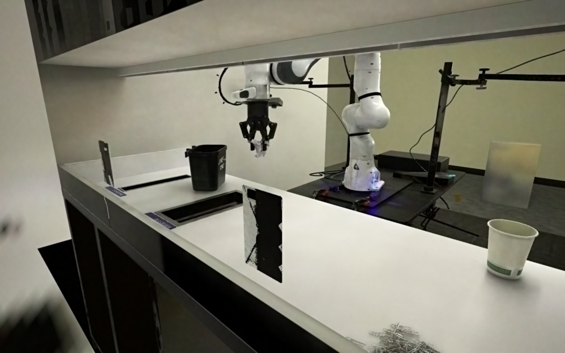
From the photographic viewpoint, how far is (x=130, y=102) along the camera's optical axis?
55.98 inches

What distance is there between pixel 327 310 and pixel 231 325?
6.87 inches

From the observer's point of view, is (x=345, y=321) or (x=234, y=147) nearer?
(x=345, y=321)

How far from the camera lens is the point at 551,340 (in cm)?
48.1

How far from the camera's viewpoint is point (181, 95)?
159.7cm

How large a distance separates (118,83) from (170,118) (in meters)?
0.285

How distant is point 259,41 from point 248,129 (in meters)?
1.308

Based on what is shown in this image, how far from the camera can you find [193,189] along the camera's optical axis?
1.229 m

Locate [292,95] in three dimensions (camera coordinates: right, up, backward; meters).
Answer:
(0.077, 0.603, -2.226)

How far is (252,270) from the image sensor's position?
67.3 cm

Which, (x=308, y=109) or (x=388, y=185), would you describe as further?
(x=308, y=109)

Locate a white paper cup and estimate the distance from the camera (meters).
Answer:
[512, 238], 0.613 meters

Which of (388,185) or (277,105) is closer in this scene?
(277,105)

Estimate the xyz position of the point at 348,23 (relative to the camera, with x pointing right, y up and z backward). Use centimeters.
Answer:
(11.3, 26.0, -51.1)

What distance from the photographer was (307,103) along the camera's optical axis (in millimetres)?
2368

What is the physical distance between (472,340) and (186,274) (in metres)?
0.507

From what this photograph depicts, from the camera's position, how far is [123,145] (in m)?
1.432

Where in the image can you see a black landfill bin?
[209,178]

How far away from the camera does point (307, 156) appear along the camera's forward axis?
8.154 feet
